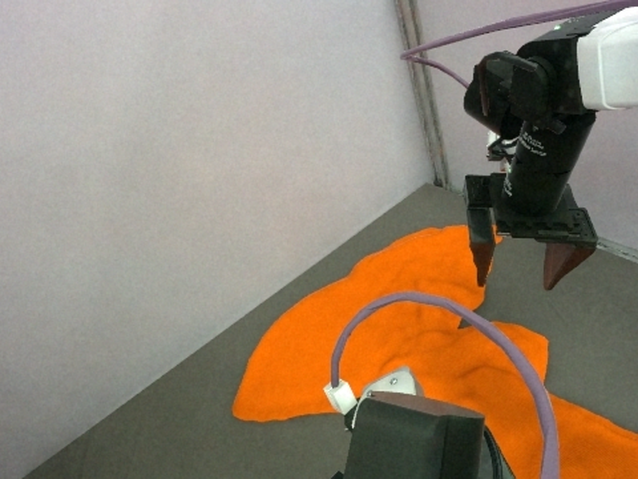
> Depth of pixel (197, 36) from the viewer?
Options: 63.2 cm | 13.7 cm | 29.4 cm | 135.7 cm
63.2 cm
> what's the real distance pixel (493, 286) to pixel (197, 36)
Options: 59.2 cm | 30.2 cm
59.2 cm
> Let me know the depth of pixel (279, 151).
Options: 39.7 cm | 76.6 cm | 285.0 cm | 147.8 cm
76.6 cm
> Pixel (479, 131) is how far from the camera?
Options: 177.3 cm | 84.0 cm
84.0 cm
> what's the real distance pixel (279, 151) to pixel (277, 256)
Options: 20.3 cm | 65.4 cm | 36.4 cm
20.3 cm
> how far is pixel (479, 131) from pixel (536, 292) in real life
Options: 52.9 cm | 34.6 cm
34.6 cm
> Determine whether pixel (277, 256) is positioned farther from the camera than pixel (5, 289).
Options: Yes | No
Yes
